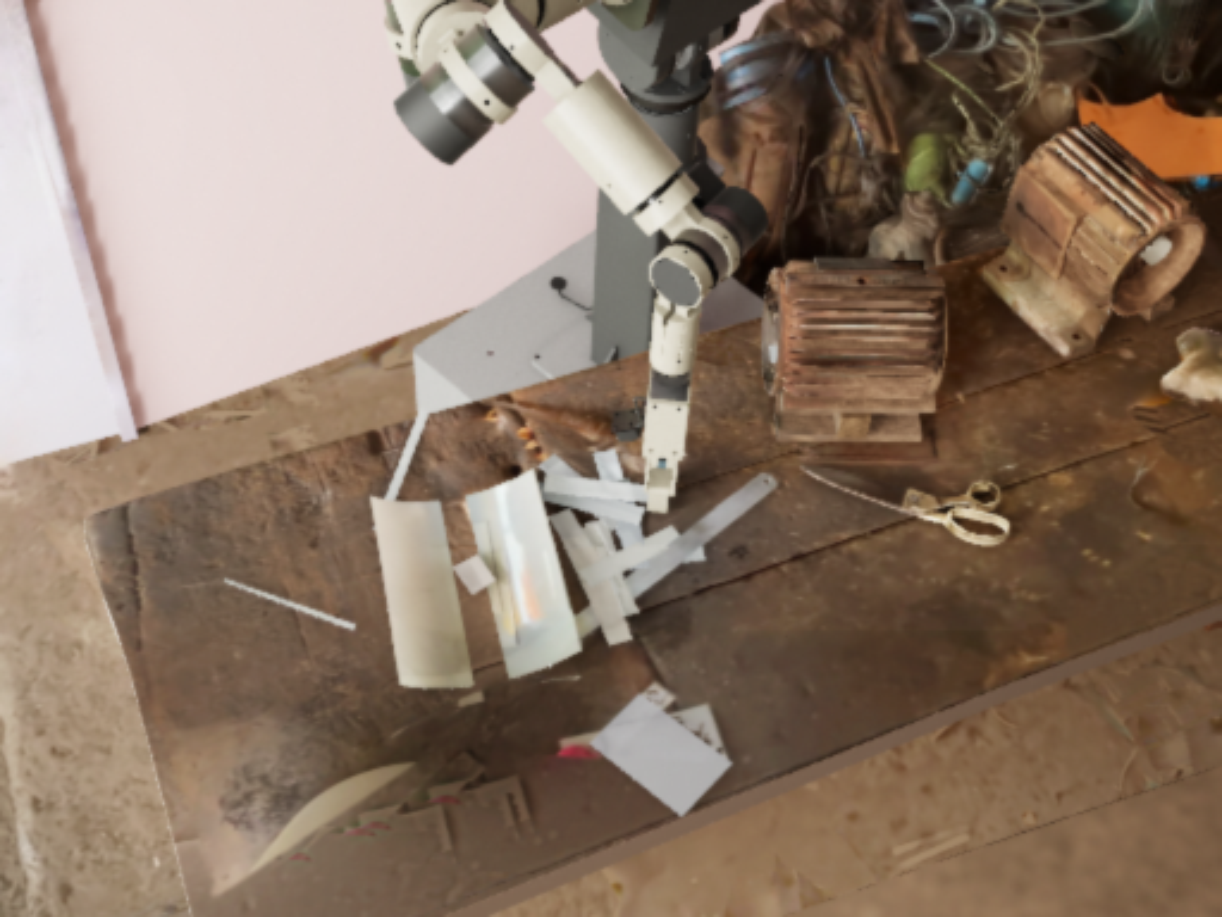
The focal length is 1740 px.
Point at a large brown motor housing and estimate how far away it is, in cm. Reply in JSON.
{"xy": [1063, 225], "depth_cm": 190.7}
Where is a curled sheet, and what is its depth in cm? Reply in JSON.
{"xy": [547, 636], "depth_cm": 169.4}
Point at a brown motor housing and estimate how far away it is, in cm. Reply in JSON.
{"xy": [826, 340], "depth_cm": 180.8}
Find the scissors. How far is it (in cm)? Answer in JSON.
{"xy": [912, 500], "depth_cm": 181.7}
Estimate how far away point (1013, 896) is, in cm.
249.9
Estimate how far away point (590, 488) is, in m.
1.82
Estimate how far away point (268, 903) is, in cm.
152.0
